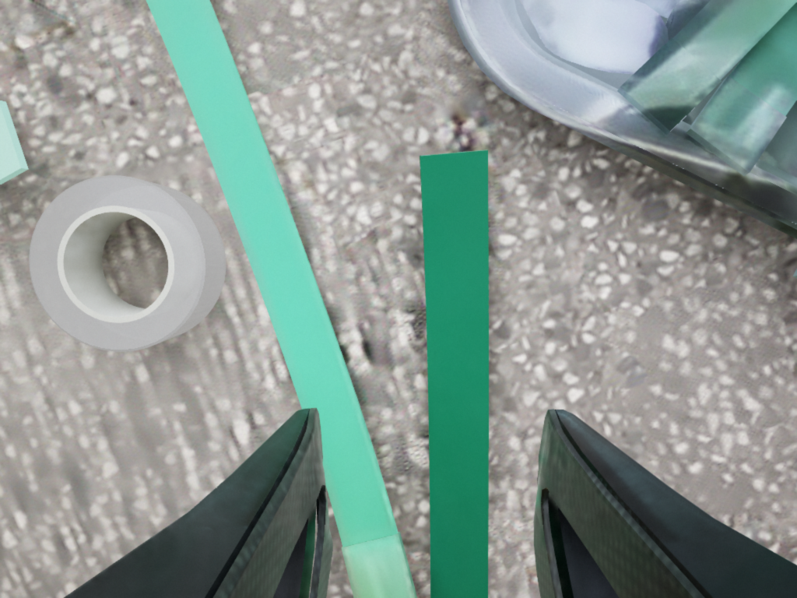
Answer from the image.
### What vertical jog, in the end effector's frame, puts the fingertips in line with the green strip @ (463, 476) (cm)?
5.2 down

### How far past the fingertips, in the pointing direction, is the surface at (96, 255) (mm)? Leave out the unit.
67

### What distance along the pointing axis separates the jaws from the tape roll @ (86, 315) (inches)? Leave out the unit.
1.9

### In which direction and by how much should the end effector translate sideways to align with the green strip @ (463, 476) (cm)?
1.3 to the right

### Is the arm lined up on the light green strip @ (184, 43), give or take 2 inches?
No.

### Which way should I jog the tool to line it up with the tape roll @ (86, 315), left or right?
left

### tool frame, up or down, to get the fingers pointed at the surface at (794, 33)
up

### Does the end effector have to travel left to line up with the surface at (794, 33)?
No.

